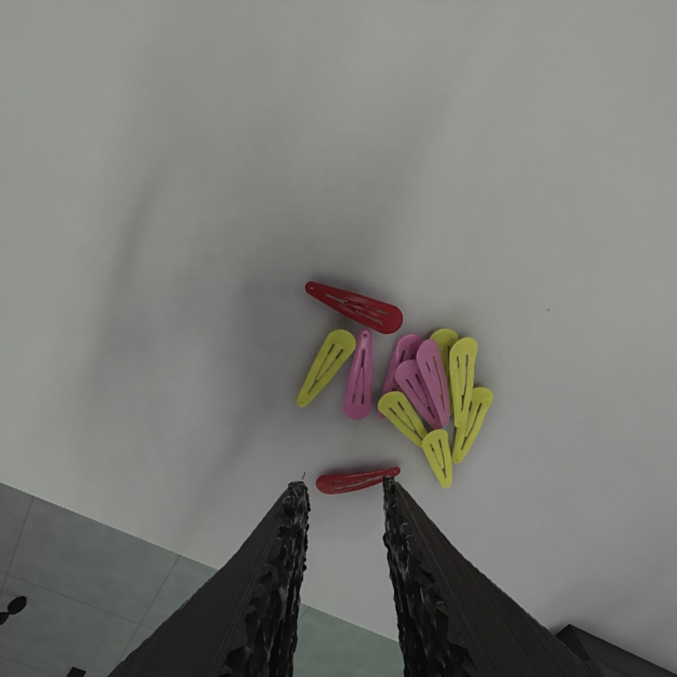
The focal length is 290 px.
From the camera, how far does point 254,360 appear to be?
134 mm

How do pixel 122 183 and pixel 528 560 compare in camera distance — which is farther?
pixel 528 560

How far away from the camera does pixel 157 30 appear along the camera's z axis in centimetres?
10.0

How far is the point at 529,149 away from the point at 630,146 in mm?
37

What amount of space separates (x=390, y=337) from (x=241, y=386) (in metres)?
0.074

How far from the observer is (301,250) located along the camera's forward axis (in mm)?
120

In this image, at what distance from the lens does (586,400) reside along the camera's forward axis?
137 millimetres

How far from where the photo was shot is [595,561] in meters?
0.166

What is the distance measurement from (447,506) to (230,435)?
12.2 cm

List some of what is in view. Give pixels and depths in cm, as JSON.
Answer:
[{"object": "red hair clip", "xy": [396, 314], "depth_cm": 12.4}, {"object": "pink hair clip", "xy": [365, 345], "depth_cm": 12.7}, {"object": "yellow hair clip", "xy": [464, 350], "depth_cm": 12.2}]

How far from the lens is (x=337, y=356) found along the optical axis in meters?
0.133

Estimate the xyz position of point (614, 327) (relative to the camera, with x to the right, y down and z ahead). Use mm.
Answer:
(121, -5, 127)

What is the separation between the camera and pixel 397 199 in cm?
11.4

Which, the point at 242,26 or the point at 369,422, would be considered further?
the point at 369,422

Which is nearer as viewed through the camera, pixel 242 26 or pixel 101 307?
pixel 242 26

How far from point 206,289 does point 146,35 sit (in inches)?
3.47

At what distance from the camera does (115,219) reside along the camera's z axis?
0.118 m

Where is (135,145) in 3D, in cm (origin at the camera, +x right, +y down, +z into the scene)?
(-7.7, -7.4, 11.0)
